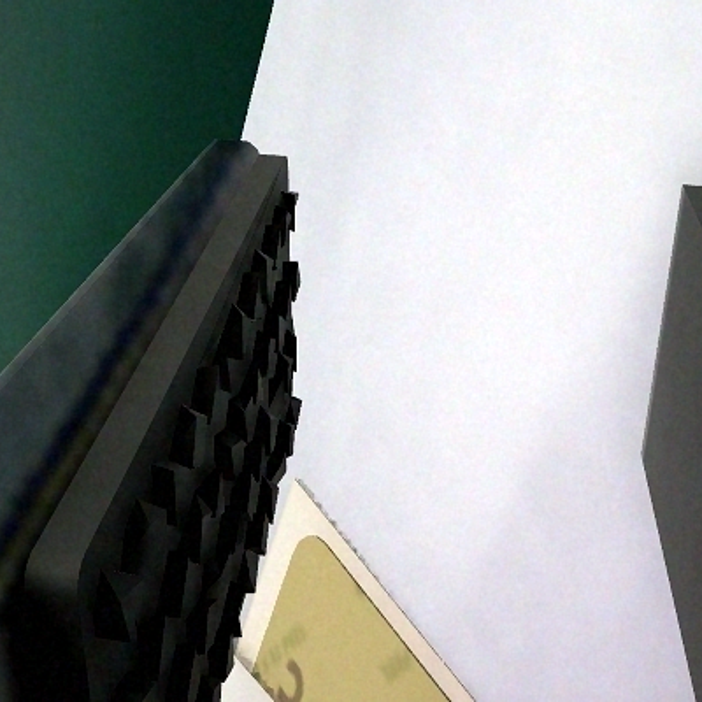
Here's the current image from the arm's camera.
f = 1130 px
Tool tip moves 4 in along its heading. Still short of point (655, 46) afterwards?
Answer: No
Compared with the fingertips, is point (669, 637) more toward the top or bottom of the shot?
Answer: Bottom
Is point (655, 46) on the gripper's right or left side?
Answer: Right
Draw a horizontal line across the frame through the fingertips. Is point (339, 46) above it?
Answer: Yes
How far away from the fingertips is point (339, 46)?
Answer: ~9.9 cm
